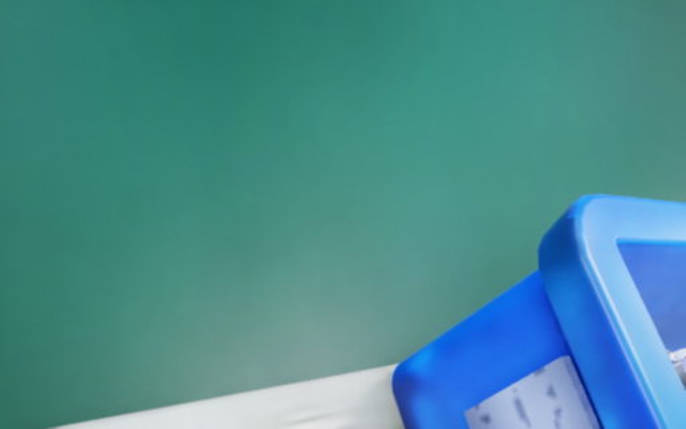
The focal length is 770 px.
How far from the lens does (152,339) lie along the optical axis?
1.150ft

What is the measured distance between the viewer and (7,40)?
400mm

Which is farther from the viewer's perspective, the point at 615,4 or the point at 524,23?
the point at 615,4

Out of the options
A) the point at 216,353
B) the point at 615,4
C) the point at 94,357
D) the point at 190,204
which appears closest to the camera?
the point at 94,357

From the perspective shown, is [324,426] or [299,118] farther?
[299,118]

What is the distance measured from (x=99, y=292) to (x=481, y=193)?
0.940ft

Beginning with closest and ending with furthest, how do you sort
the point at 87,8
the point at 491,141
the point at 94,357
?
the point at 94,357
the point at 87,8
the point at 491,141

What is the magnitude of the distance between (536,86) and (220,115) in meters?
0.326

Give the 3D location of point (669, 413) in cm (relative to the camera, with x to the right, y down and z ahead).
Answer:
(11.3, 6.9, 26.7)

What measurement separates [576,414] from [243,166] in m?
0.227

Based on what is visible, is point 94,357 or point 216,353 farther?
point 216,353

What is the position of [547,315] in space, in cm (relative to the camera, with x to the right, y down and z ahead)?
(8.5, 4.2, 32.1)

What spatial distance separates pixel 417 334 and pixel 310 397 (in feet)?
0.295

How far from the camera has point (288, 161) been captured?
0.458 meters

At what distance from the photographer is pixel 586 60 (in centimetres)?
74.3

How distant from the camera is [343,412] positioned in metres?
0.376

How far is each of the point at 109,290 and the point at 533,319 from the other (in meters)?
0.191

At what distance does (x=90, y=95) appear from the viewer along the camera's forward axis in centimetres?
40.8

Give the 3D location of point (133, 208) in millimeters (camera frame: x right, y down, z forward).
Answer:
(-105, -3, 384)

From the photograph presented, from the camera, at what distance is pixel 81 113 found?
1.309ft

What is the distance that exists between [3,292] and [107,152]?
97 mm

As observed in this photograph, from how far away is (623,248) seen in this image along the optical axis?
12.52 inches

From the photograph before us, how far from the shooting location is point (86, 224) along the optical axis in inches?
14.38
